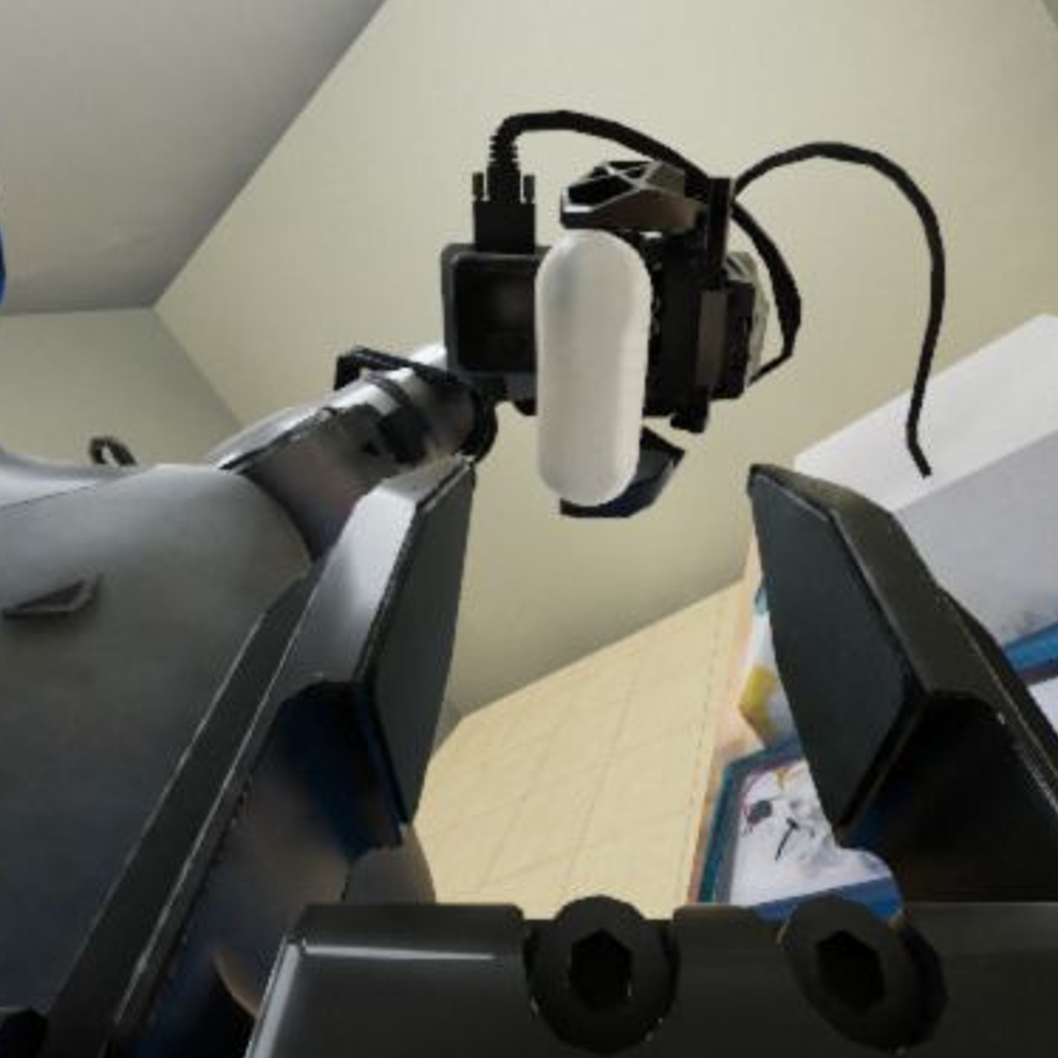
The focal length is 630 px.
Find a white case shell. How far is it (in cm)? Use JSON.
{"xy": [584, 323], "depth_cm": 12.4}
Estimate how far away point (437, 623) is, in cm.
7.9
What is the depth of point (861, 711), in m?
0.064
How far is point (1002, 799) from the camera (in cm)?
5.2
